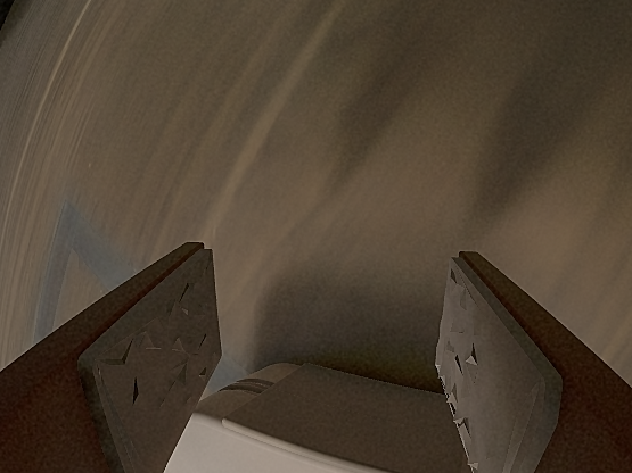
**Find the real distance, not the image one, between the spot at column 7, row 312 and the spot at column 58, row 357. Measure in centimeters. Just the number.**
28.3

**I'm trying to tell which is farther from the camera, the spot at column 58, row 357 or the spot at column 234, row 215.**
spot at column 234, row 215

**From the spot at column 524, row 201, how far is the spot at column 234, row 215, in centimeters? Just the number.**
9.8

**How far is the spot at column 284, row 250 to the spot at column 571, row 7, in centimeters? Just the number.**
12.8

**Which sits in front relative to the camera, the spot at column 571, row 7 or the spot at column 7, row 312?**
spot at column 571, row 7

